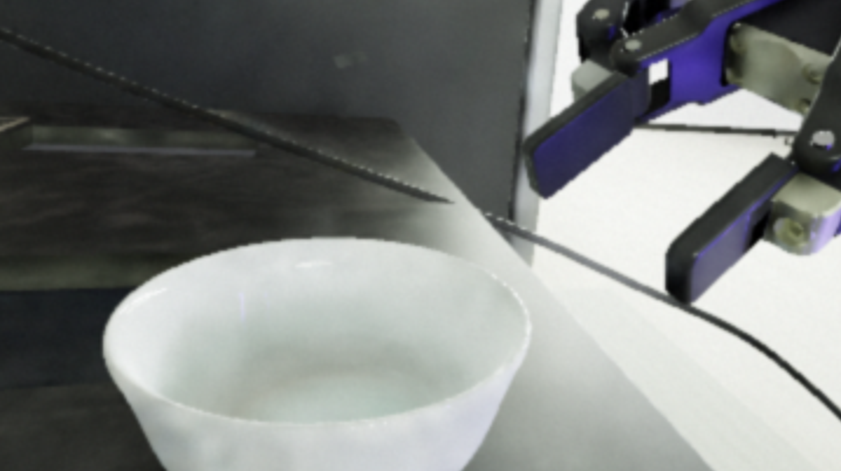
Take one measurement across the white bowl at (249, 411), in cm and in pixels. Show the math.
True span ≈ 8.9 cm
Edges: (117, 386), (507, 386)
Span in the image = 507 - 117 = 390 px
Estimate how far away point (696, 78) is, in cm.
18.1
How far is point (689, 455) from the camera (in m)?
0.208
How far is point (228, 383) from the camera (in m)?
0.206
